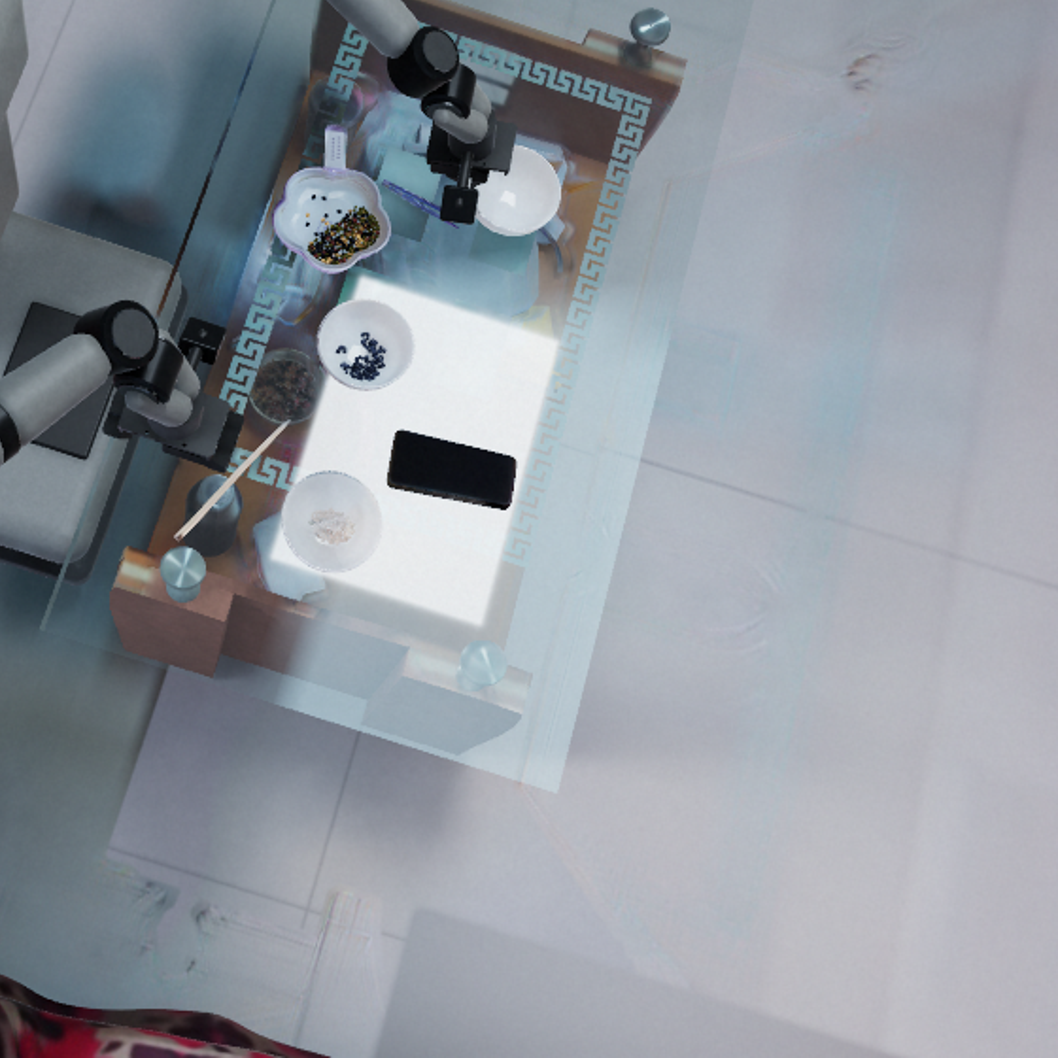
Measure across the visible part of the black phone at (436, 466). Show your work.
True size ≈ 15.9 cm
Opposite edges: (389, 457), (515, 482)
Size in pixels = √((515 − 389)² + (482 − 457)²) = 128 px
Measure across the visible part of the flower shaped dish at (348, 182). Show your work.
True size ≈ 14.4 cm
Opposite edges: (304, 168), (354, 263)
Size in pixels = √((354 − 304)² + (263 − 168)²) = 107 px
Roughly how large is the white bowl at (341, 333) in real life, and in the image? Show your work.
True size ≈ 12.1 cm
Opposite edges: (317, 344), (415, 344)
Size in pixels = 415 − 317 = 98 px
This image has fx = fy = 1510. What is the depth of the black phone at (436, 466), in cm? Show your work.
Distance from the camera = focal length × true size / size in pixels = 1510 × 15.9 / 128 = 187.6 cm
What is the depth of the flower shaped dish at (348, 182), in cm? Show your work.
Distance from the camera = focal length × true size / size in pixels = 1510 × 14.4 / 107 = 203.2 cm
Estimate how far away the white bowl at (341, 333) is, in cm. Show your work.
Distance from the camera = focal length × true size / size in pixels = 1510 × 12.1 / 98 = 186.4 cm
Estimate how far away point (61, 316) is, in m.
2.134
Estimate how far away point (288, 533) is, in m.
1.797
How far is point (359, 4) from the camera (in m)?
1.633
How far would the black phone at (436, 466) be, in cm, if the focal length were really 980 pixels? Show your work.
Distance from the camera = focal length × true size / size in pixels = 980 × 15.9 / 128 = 121.7 cm
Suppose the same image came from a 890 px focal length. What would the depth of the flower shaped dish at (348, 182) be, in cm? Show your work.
Distance from the camera = focal length × true size / size in pixels = 890 × 14.4 / 107 = 119.8 cm
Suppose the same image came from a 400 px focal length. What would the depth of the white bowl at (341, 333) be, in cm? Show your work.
Distance from the camera = focal length × true size / size in pixels = 400 × 12.1 / 98 = 49.4 cm
